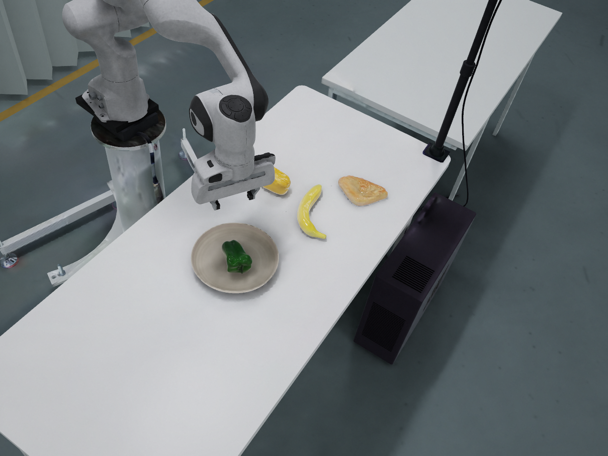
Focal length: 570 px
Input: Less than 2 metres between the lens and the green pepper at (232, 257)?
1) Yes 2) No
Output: 1
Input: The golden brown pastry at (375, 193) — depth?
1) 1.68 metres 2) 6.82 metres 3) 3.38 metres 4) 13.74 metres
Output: 1
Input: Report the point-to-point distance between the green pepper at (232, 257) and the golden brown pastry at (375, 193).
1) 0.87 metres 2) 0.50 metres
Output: 2
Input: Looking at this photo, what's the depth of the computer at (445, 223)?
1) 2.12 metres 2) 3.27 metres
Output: 1
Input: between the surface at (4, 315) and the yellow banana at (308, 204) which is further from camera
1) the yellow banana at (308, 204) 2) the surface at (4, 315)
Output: 2
